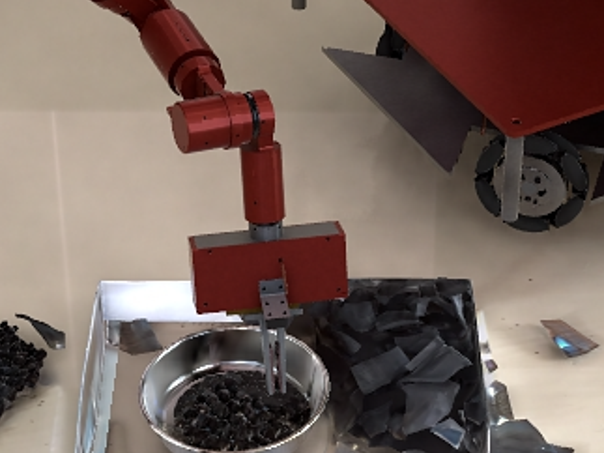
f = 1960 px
Give the 3D distance separating the silvery-white tray box at (111, 369) and the dark grey creased sheet at (431, 360). (Unit: m) Roughly is fine. Format: JSON
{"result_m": 0.4}
Where along the depth axis is the dark grey creased sheet at (431, 360), counting from the camera (m)? Roughly is fine. Format: JSON
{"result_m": 2.2}
how far is the spot at pixel (543, 328) from the steel bowl at (167, 377) in real life
(Unit: m) Roughly is fine. Format: JSON
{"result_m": 0.5}
Can you measure the spot at pixel (62, 328) to the spot at pixel (85, 414) (m)? Roughly is fine. Format: JSON
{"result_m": 0.2}
What depth does the camera see the silvery-white tray box at (111, 369) at (m)? Roughly is fine. Format: JSON
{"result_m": 2.3}
Seen from the camera, which is farther off, the spot at pixel (219, 173) or the spot at pixel (85, 414)? Format: JSON
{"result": "spot at pixel (219, 173)"}
Tell me the distance between the spot at pixel (399, 437) and the spot at pixel (210, 87). (Unit: m) Roughly is fine. Format: JSON
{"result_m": 0.4}
How far from the camera would you say the spot at pixel (399, 437) is (m)? Roughly is fine. Format: JSON
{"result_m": 2.1}
